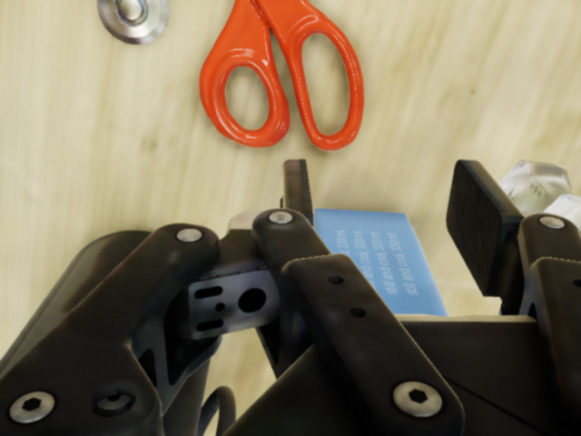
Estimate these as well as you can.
How long is a straight line from the fingertips to the scissors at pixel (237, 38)?
1. 134mm
2. 243mm
1
How far forward until the jaws are level with pixel (359, 111)?
1. 120mm
2. 83mm
1
Relative to the claw's center line in the wrist camera, how far up or down is pixel (311, 52)?
Up by 11mm.
In the wrist camera image, what side-to-side and up-down translation aligns the tool tip with pixel (79, 281)?
1. left by 118mm, up by 77mm
2. right by 118mm, up by 77mm
3. right by 118mm, down by 77mm
4. left by 118mm, down by 77mm
4
Where's pixel (311, 52) relative to the claw, left or right?
1. right
2. left
2
